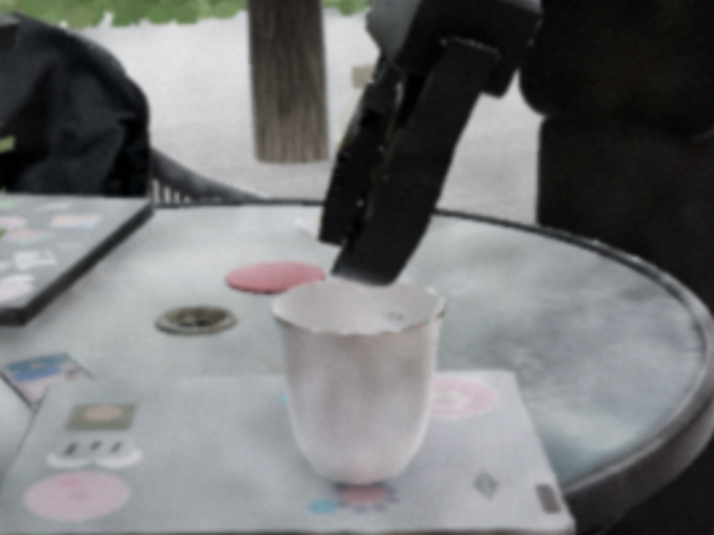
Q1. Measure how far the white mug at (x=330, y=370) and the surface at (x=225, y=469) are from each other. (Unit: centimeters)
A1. 9.9

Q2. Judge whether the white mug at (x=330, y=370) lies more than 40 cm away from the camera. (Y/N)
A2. Y

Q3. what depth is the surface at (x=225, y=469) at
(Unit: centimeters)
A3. 74.1

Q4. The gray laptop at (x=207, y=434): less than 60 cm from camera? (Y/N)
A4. N

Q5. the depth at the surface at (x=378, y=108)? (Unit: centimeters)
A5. 66.8

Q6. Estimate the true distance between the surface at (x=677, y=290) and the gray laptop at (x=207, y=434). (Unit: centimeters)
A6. 46.7

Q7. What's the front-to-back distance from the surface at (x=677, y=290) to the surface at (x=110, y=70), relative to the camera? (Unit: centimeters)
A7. 49.5

